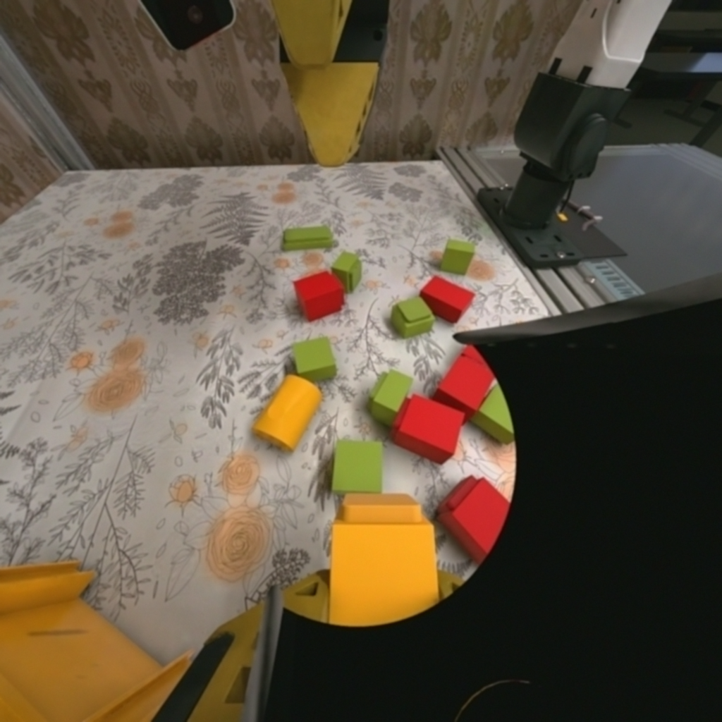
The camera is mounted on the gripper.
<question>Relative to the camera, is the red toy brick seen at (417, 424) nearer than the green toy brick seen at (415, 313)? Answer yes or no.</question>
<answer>Yes</answer>
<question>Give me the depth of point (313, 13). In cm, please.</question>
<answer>8.9 cm</answer>
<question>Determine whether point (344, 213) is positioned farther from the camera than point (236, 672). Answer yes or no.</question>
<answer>Yes</answer>
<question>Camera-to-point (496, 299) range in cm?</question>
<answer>29.8 cm</answer>
